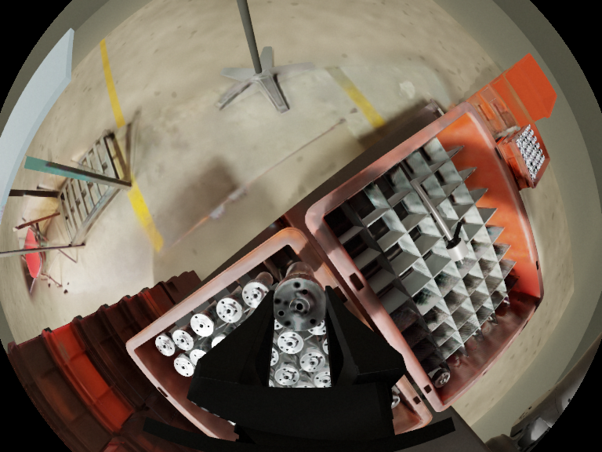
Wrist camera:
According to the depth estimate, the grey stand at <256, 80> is 1135mm from the camera.
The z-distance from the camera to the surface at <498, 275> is 305mm.
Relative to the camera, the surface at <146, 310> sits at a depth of 655mm.
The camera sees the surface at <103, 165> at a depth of 1126mm.
